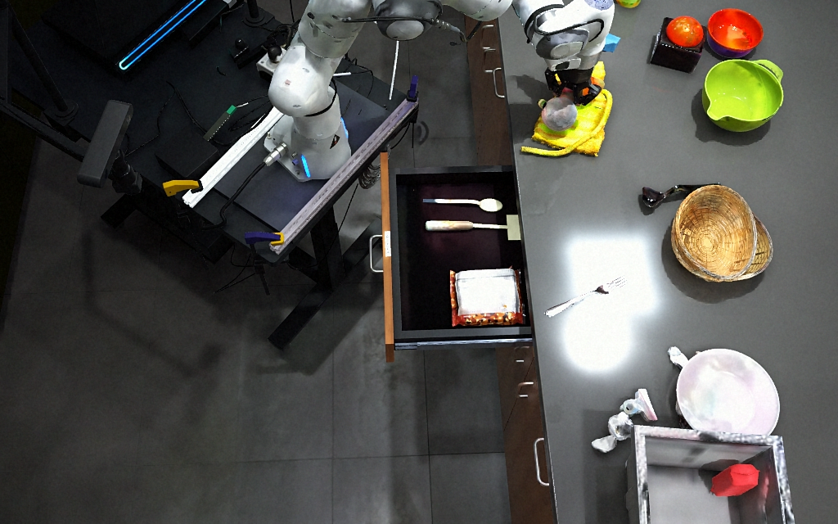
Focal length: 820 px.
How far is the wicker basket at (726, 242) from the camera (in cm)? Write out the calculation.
Real size ≈ 18.9 cm
Edges: (674, 232), (756, 232)
Apparent size = 756 − 674 = 82 px
Depth = focal length × real size ÷ apparent size = 820 × 18.9 ÷ 82 = 189.0 cm
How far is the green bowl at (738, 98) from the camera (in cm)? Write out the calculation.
Real size ≈ 19.2 cm
Edges: (702, 95), (783, 95)
Apparent size = 783 − 702 = 81 px
Depth = focal length × real size ÷ apparent size = 820 × 19.2 ÷ 81 = 194.4 cm
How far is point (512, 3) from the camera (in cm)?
175.2
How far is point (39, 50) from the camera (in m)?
2.22
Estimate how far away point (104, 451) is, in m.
2.55
